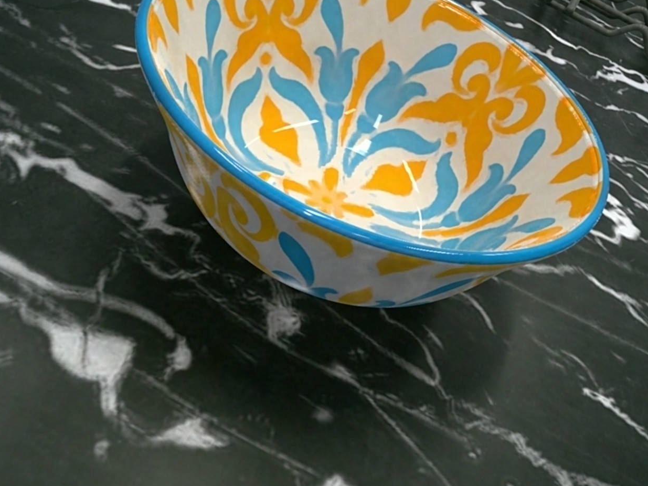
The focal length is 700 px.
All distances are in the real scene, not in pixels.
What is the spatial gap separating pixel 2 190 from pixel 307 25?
0.328ft

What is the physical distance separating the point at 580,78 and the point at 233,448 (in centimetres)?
27.1

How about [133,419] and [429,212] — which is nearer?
[133,419]

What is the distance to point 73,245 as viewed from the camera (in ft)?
0.584

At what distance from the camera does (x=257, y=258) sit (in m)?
0.160

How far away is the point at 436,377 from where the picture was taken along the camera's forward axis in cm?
18.7

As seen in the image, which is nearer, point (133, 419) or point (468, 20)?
point (133, 419)

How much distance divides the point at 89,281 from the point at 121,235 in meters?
0.018

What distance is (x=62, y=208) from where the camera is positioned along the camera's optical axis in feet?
0.608

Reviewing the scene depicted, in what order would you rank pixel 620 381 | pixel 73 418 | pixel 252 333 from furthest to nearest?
pixel 620 381 → pixel 252 333 → pixel 73 418

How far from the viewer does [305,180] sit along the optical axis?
0.682 feet

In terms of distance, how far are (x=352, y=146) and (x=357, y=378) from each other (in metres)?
0.081

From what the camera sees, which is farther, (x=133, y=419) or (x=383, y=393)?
(x=383, y=393)

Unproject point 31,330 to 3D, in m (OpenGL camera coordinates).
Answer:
(-0.066, -0.020, -0.158)

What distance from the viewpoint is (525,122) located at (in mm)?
206

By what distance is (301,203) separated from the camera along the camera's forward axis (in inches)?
5.15

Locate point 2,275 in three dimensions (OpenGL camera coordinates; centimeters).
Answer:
(-7.6, -0.8, -16.6)

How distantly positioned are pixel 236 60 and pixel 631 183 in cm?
17.8

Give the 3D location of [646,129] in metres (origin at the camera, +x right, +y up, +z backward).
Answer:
(0.152, 0.053, -0.330)

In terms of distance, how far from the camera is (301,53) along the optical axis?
0.218 m

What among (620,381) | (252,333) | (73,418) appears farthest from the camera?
(620,381)

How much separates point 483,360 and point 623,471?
0.045 meters

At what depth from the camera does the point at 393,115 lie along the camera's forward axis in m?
0.228
